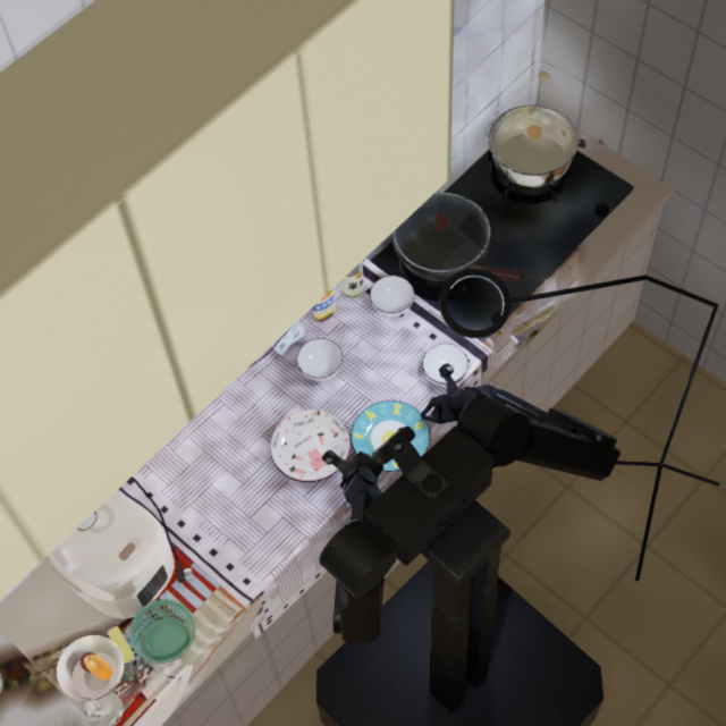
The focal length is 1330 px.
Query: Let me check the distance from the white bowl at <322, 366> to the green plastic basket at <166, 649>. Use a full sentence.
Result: The straight-line distance between the white bowl at <322, 366> and the green plastic basket at <166, 649> is 0.82 m.
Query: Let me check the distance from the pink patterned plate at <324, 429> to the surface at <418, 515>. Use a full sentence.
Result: The straight-line distance between the pink patterned plate at <324, 429> and the surface at <418, 515> is 0.75 m.
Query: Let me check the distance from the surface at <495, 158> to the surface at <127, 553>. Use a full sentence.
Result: The straight-line distance between the surface at <495, 158> and the surface at <127, 553> is 1.50 m.
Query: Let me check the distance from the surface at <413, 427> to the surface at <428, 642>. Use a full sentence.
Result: The straight-line distance between the surface at <413, 427> and the surface at <428, 642> is 0.68 m.
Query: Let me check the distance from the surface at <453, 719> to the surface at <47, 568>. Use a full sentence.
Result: The straight-line distance between the surface at <453, 719> and the surface at <47, 568> is 1.15 m.
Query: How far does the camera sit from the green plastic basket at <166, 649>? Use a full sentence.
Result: The distance from the camera to the green plastic basket at <166, 649> is 3.10 m.
